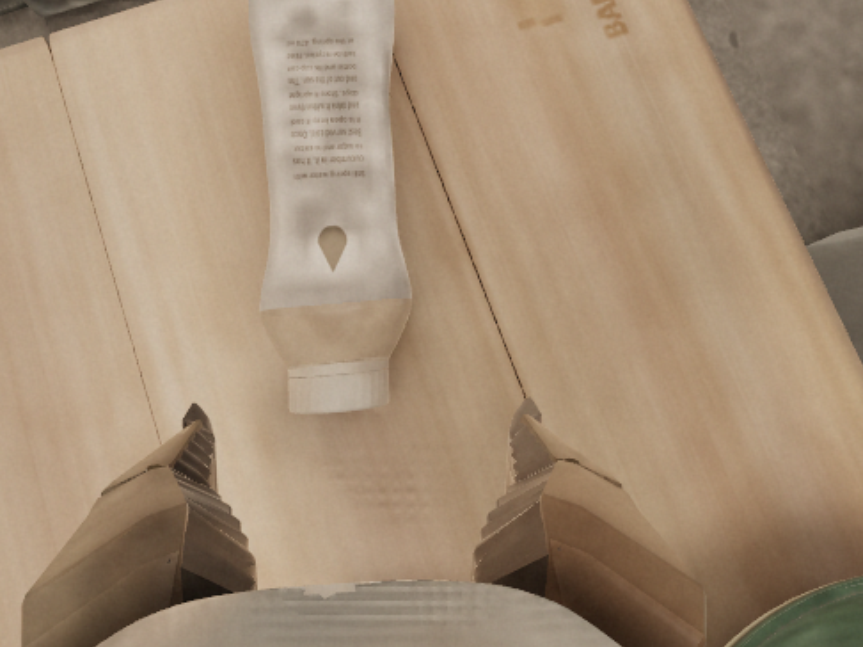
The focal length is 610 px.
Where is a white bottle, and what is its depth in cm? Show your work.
Pixel: (315, 287)
Edge pixels: (264, 144), (392, 139)
Size in pixels = √((392 - 264)² + (144 - 139)²) = 128 px
Real size ≈ 4.9 cm
Distance = focal length · real size / size in pixels = 610 · 4.9 / 128 = 23.4 cm
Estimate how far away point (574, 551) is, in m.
0.093
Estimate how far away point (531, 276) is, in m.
0.279
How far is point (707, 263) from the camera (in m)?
0.279
